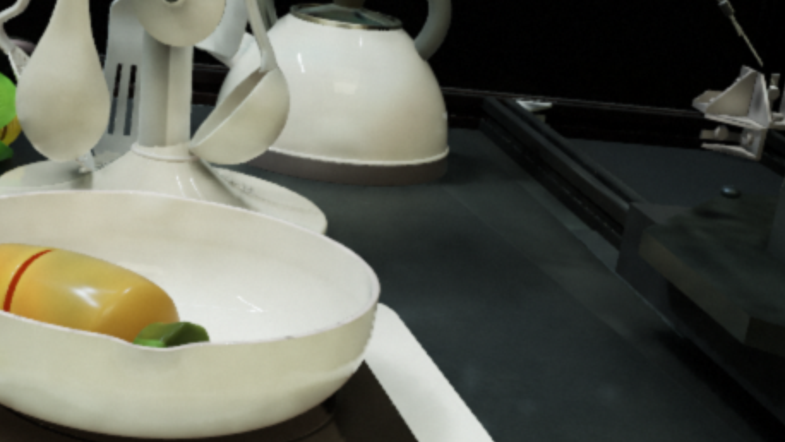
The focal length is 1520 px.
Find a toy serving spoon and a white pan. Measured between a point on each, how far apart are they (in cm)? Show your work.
Toy serving spoon: at (62, 131), depth: about 58.6 cm
White pan: at (271, 357), depth: about 34.0 cm
Gap in the image plane: about 12.3 cm
Depth gap = 58.6 - 34.0 = 24.6 cm
Total distance = sqrt(gap in the image plane^2 + depth gap^2) = sqrt(12.3^2 + 24.6^2) = 27.5 cm
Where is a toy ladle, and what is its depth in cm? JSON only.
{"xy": [252, 127], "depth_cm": 59.6}
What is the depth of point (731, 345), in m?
0.493
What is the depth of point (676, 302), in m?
0.534
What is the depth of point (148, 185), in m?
0.604
